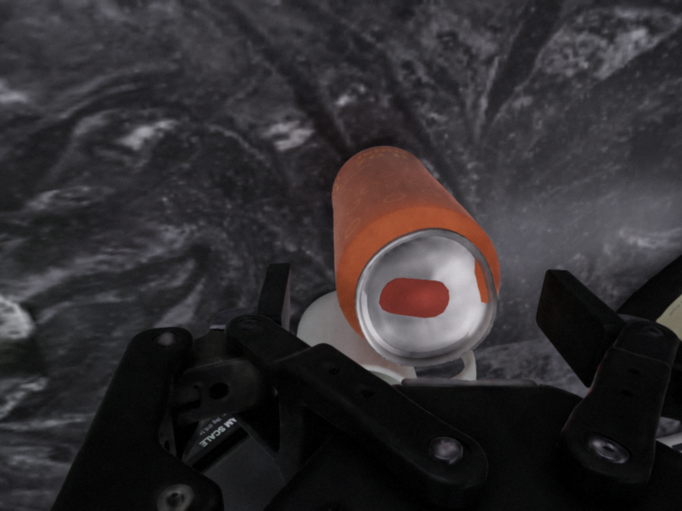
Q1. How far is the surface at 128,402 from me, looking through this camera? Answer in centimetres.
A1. Approx. 8.4 cm

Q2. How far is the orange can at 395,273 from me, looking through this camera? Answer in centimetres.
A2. Approx. 15.9 cm

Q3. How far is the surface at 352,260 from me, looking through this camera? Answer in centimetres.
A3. Approx. 16.7 cm

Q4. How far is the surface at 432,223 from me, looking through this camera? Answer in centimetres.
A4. Approx. 16.0 cm

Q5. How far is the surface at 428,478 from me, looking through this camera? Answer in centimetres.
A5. Approx. 6.7 cm

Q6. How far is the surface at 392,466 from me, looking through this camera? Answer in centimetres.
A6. Approx. 7.2 cm

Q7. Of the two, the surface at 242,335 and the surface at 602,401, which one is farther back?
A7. The surface at 242,335

